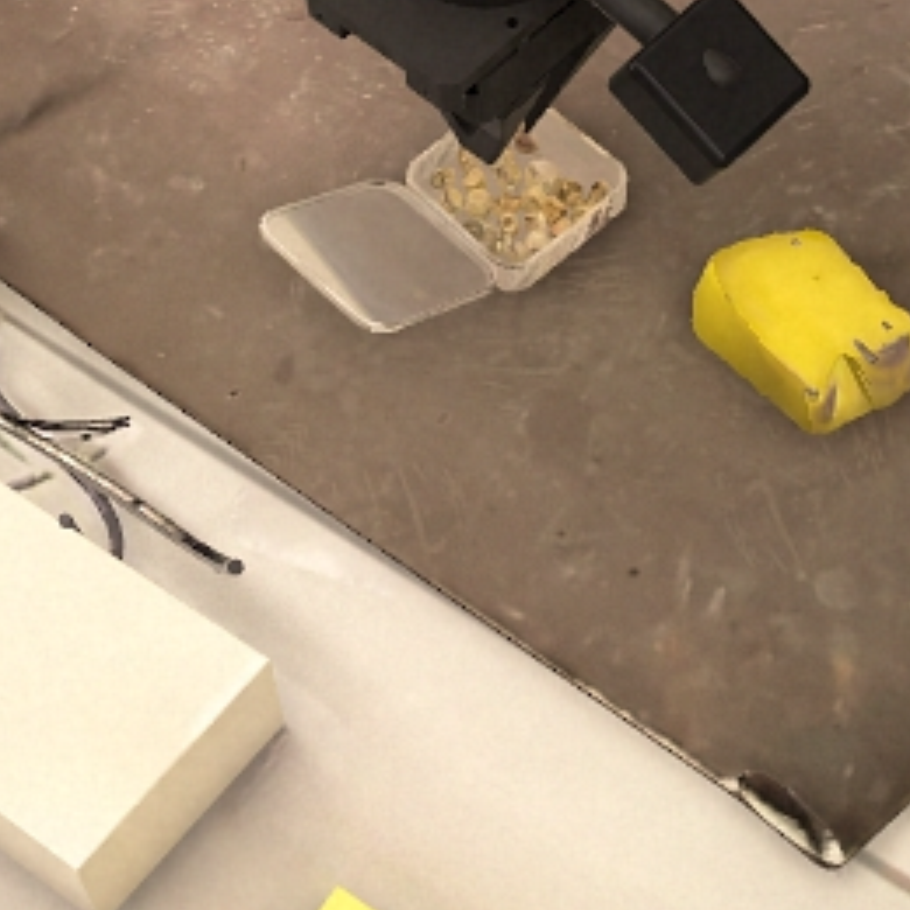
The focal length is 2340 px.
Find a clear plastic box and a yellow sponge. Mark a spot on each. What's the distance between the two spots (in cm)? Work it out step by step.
Clear plastic box: pixel (379, 257), depth ≈ 76.8 cm
Yellow sponge: pixel (785, 344), depth ≈ 74.2 cm
Offset across the image ≈ 13.2 cm
Depth offset = 76.8 − 74.2 = 2.6 cm
Total distance = √(offset across the image² + depth offset²) = √(13.2² + 2.6²) = 13.5 cm
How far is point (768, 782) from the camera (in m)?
0.68
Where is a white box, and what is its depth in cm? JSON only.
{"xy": [138, 733], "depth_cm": 66.3}
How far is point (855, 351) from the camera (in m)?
0.74
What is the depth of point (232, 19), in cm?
86.5
